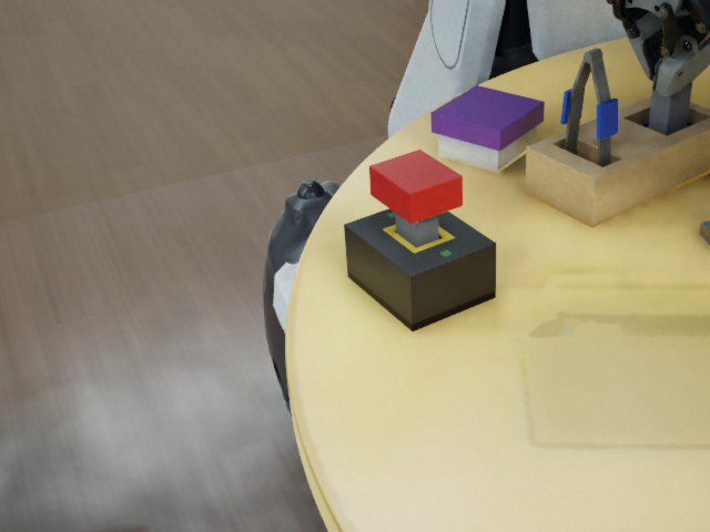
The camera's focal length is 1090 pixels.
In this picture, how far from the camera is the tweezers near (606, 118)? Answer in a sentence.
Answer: Looking through the camera, the tweezers near (606, 118) is about 76.7 cm away.
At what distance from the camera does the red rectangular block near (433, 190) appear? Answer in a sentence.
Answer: The distance from the camera to the red rectangular block near (433, 190) is 66.7 cm.
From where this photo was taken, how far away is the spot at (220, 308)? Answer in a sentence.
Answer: The camera sees the spot at (220, 308) at a depth of 206.4 cm.
